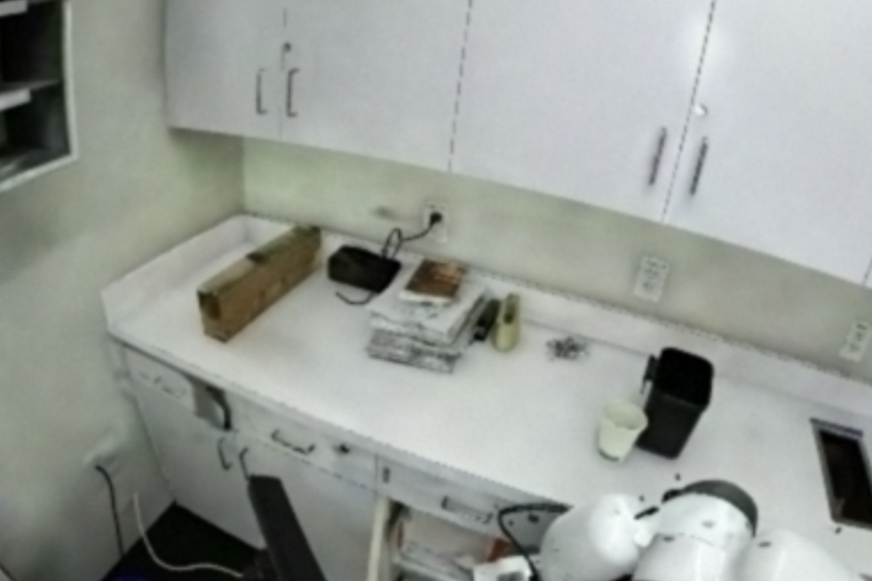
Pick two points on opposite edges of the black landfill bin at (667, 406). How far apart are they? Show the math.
Real span ≈ 11.4 cm
Opposite edges: (647, 395), (702, 413)
Apparent span = √((702 − 647)² + (413 − 395)²) = 58 px
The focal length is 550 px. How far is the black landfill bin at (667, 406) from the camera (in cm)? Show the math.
Distance = focal length × real span ÷ apparent span = 550 × 11.4 ÷ 58 = 108.1 cm
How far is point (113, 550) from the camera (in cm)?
130.8
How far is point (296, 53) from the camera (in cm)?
101.9
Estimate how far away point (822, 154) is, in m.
0.827
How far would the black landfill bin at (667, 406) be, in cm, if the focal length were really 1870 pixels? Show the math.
Distance = focal length × real span ÷ apparent span = 1870 × 11.4 ÷ 58 = 367.6 cm
